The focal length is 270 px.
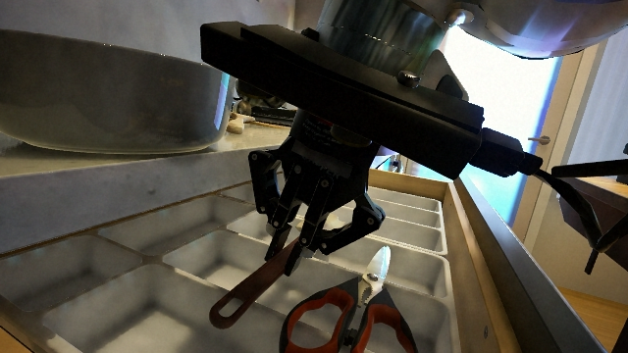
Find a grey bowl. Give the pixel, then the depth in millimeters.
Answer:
(118, 94), 162 millimeters

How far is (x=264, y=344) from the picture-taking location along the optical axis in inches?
8.46

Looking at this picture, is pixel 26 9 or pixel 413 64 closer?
pixel 413 64

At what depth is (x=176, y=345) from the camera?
8.74 inches

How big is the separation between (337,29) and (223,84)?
0.102 m

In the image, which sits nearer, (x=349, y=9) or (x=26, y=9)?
(x=349, y=9)

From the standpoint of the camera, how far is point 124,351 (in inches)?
8.35

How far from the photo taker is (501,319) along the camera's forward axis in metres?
0.171

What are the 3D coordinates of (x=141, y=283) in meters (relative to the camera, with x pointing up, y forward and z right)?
(-0.101, 0.251, -0.161)

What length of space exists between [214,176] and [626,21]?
0.886ft

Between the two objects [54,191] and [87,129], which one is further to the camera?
[87,129]

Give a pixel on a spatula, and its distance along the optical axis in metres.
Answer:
(243, 288), 0.212 metres

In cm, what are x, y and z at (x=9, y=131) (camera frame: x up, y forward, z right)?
(2.8, 16.6, -18.8)

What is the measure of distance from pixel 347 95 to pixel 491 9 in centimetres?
10.1

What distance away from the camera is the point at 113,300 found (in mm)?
229

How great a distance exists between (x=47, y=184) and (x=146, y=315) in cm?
17.0

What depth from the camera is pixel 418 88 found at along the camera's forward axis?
123mm

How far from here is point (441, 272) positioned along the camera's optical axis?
12.55 inches

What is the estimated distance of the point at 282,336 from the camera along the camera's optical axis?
0.561 ft
